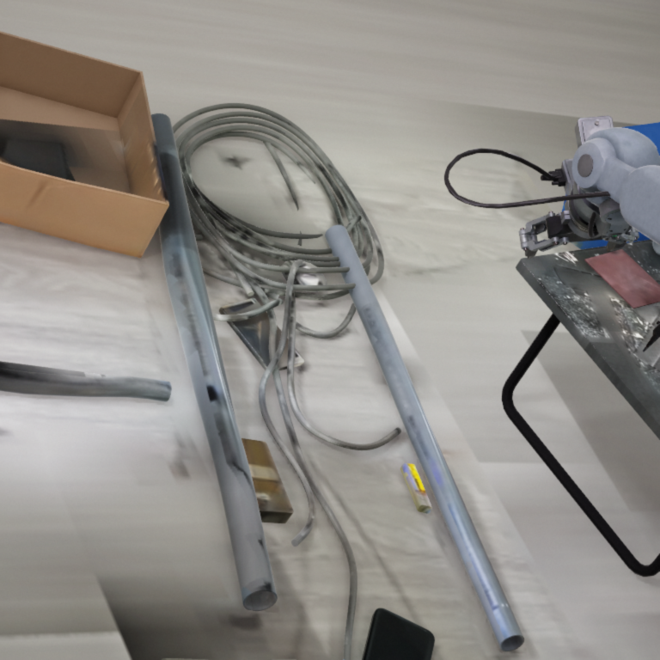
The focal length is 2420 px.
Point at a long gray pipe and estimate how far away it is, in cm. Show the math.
Position in the image: (451, 506)
Edges: (410, 443), (433, 433)
Span in pixels = √((433 − 410)² + (443 − 433)²) = 25 px
Real span ≈ 3.4 cm
Depth = focal length × real span / span in pixels = 2420 × 3.4 / 25 = 329.1 cm
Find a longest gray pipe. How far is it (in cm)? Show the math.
Position in the image: (178, 247)
Edges: (187, 366), (222, 359)
Span in pixels = √((222 − 187)² + (366 − 359)²) = 36 px
Real span ≈ 4.7 cm
Depth = focal length × real span / span in pixels = 2420 × 4.7 / 36 = 315.9 cm
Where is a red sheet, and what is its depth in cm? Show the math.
Position in the image: (638, 296)
Edges: (604, 254), (653, 303)
Span in pixels = √((653 − 604)² + (303 − 254)²) = 69 px
Real span ≈ 9.9 cm
Depth = focal length × real span / span in pixels = 2420 × 9.9 / 69 = 347.2 cm
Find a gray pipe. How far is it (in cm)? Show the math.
Position in the image: (142, 388)
Edges: (83, 396), (86, 372)
Span in pixels = √((86 − 83)² + (396 − 372)²) = 24 px
Real span ≈ 3.2 cm
Depth = focal length × real span / span in pixels = 2420 × 3.2 / 24 = 322.7 cm
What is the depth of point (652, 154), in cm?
272.6
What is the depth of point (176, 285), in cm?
323.0
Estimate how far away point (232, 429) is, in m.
3.04
